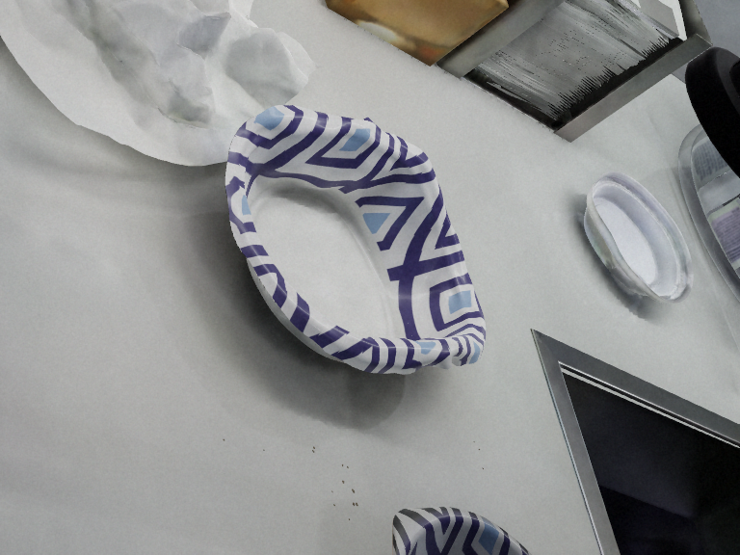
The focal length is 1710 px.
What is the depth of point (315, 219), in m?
0.78
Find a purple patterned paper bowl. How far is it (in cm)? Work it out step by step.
Position in the image: (322, 189)
Opposite edges: (302, 107), (391, 372)
Span in pixels = sqrt((391 - 302)**2 + (372 - 107)**2) = 280 px
Physical span ~ 12.3 cm
Distance from the camera = focal length * physical span / span in pixels = 1710 * 12.3 / 280 = 75.1 cm
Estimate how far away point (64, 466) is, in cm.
58.2
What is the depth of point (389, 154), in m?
0.78
